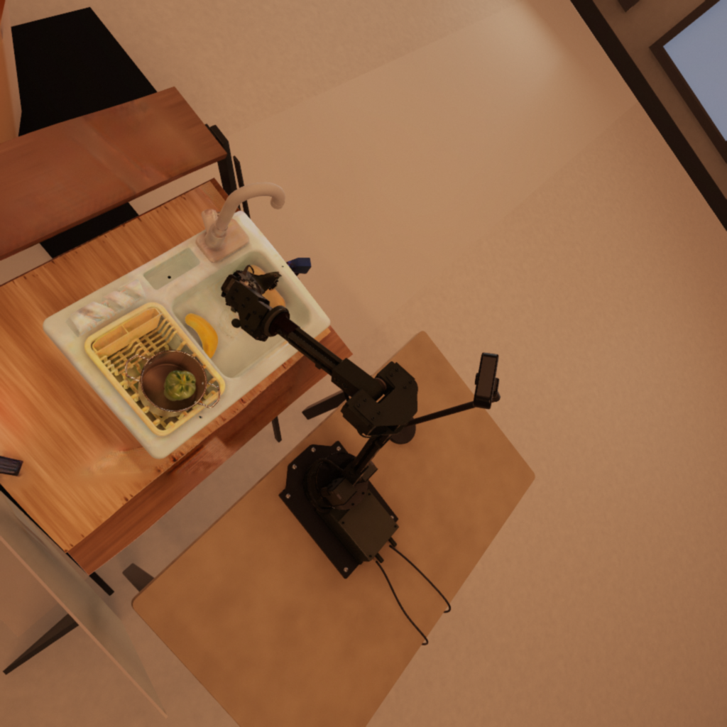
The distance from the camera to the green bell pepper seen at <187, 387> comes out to 815 millimeters.
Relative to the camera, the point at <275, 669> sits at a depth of 885 millimeters.
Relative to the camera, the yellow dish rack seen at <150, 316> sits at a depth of 846 millimeters.
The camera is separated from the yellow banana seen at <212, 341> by 897 millimeters.
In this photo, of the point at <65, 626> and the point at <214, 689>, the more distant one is the point at <65, 626>.
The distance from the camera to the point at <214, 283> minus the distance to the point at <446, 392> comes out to -245 millimeters.
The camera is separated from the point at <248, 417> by 961 millimeters.
